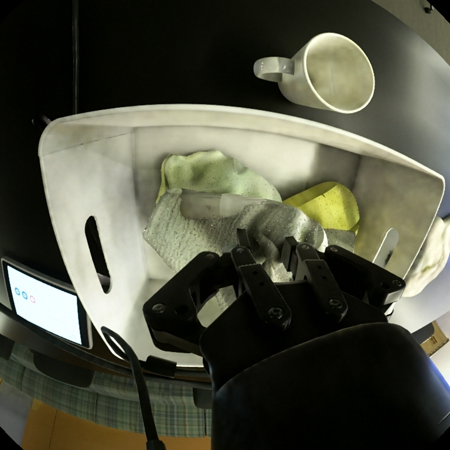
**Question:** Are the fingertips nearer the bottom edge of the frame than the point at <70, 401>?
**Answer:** No.

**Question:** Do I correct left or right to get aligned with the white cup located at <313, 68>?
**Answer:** Should be right.

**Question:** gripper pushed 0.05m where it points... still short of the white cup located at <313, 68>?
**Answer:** Yes

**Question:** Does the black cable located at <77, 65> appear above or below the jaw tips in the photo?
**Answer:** In the photo, the black cable located at <77, 65> is above the jaw tips.

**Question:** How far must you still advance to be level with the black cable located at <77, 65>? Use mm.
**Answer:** Still 81mm.

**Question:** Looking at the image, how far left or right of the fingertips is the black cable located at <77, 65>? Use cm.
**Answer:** From here, 22.3cm left.

